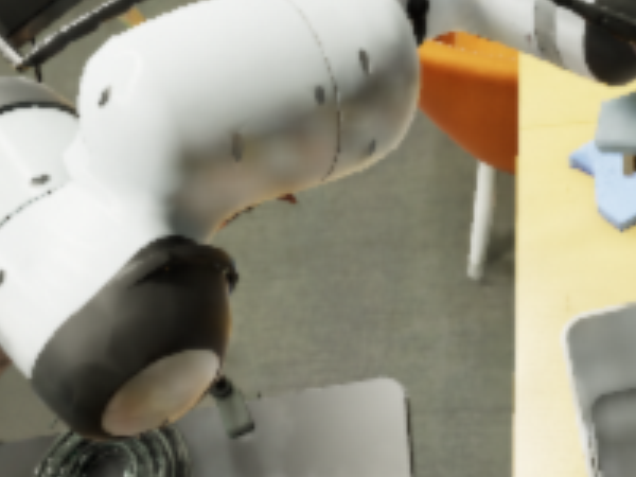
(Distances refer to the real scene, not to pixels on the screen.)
the spot at pixel (131, 106) to the spot at pixel (427, 217) straight line = 163.0 cm
range the spot at pixel (46, 249) to the spot at pixel (596, 236) = 74.0 cm
the spot at pixel (634, 284) depth value = 110.8 cm
depth to the spot at pixel (596, 236) = 115.4 cm
closer to camera (the spot at pixel (46, 249) vs the spot at pixel (427, 217)) = The spot at pixel (46, 249)
the spot at pixel (354, 389) depth = 113.4 cm
farther one between the spot at pixel (131, 106) and the spot at pixel (55, 449) = The spot at pixel (55, 449)
